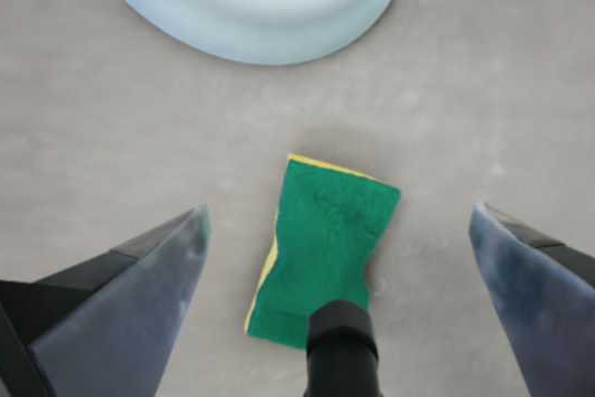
| required lateral move for the spot at pixel column 46, row 224 | Left. |
| remaining stroke from fingertips to the spot at pixel column 458, row 109 | 6.2 inches. |
| the spot at pixel column 108, row 236 left-right relation to gripper | Left. |
| forward reach from the gripper tips to the spot at pixel column 46, row 224 | 2.3 inches. |
